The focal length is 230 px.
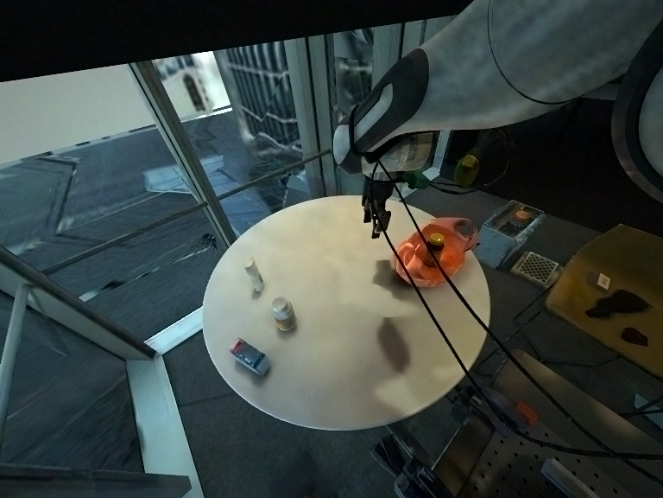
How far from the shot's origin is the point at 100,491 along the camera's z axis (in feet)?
2.573

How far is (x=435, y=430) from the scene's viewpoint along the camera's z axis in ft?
4.258

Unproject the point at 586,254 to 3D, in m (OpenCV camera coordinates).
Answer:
(1.202, 0.026, 1.104)

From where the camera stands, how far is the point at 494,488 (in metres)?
0.422

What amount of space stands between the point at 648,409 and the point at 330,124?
2.538 m

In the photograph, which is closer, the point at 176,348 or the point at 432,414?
the point at 432,414

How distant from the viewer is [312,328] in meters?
0.647

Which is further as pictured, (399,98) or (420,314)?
(420,314)

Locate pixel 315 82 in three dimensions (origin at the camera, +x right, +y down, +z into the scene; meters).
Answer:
(-0.111, -1.159, 1.634)

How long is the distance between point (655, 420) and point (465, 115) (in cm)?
215.8

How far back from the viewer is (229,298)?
2.454 ft

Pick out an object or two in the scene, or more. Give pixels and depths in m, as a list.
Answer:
- yellow seat (641,255): 0.991 m
- medicine bottle (284,322): 0.618 m
- light blue box (508,239): 1.833 m
- lattice plate (527,271): 1.952 m

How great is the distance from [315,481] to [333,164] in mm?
2027

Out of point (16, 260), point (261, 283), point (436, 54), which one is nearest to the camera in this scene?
point (436, 54)

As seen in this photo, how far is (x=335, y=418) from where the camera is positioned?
19.42 inches

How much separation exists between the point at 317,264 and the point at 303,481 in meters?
1.196

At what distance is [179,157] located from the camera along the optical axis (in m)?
1.365

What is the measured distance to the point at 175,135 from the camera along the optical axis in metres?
1.161
